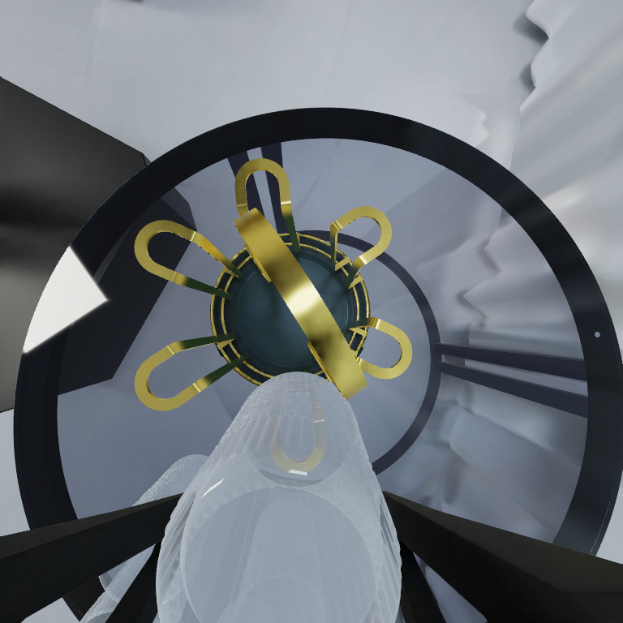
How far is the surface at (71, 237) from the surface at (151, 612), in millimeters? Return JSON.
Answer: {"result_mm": 641}
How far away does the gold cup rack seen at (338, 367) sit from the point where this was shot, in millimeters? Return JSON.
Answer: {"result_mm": 93}
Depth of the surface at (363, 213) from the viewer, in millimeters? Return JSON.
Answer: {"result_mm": 146}
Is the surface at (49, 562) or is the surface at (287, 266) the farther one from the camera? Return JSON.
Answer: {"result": "surface at (287, 266)"}
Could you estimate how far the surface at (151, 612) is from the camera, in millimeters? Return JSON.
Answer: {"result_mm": 67}
